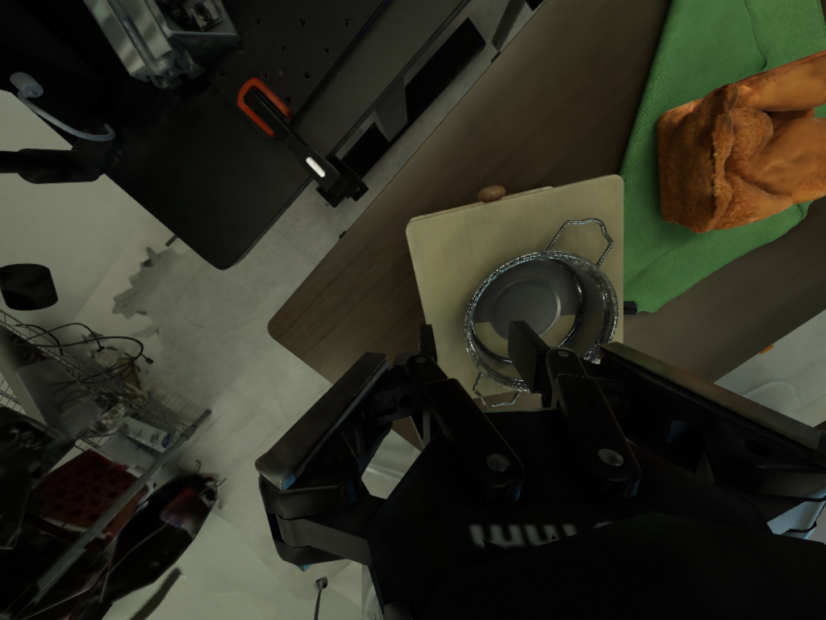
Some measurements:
The lateral shift required before the jaws line up with point (160,41) is 210mm left.
The horizontal offset in the image from the tool tip to the silver pot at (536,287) is 59mm right.
The lateral move that lines the hand up with point (221,38) is 179mm left.
The side-to-side move that centers the gripper on point (573,178) is 128mm right.
Along the gripper's pointing direction, the silver pot lies ahead of the fingertips by 61mm.
